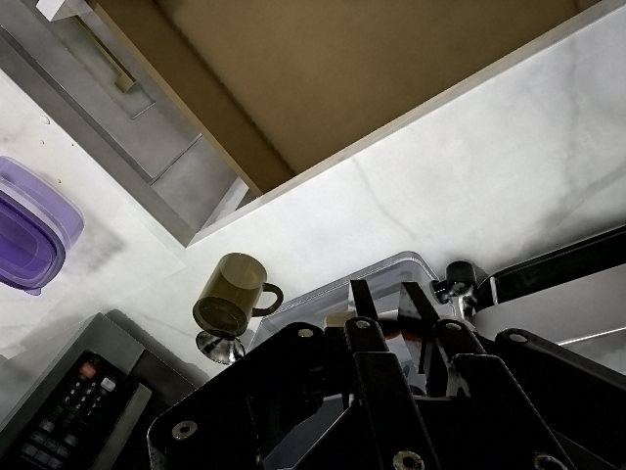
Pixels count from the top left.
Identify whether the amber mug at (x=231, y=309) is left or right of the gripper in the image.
left
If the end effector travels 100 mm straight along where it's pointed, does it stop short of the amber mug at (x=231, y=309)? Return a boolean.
True
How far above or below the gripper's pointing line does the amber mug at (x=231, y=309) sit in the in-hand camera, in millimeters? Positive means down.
133
